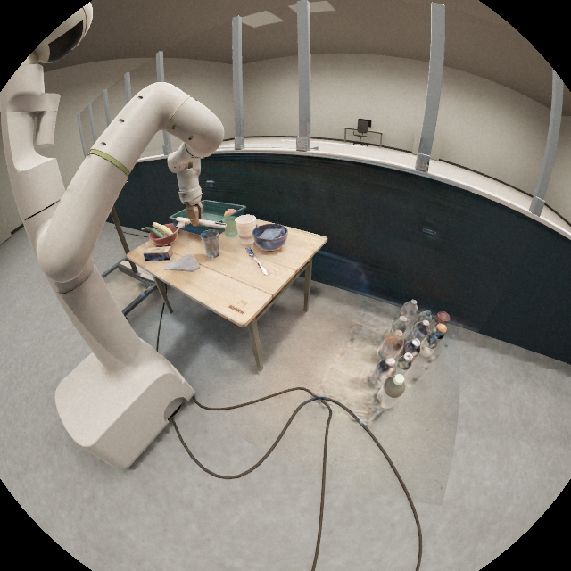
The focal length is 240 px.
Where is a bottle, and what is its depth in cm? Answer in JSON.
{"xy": [394, 385], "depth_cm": 77.9}
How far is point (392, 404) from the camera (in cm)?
82.3
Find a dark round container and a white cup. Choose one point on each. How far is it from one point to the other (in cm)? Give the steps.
Dark round container: pixel (273, 245), depth ≈ 89.7 cm
White cup: pixel (243, 230), depth ≈ 94.1 cm
Difference across the image ≈ 14.6 cm
Depth difference = 94.1 - 89.7 = 4.4 cm
Distance = √(difference across the image² + depth difference²) = √(14.6² + 4.4²) = 15.2 cm
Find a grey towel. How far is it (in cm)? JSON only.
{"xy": [183, 262], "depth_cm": 89.3}
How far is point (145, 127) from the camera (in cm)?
35.1
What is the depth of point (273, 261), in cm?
89.6
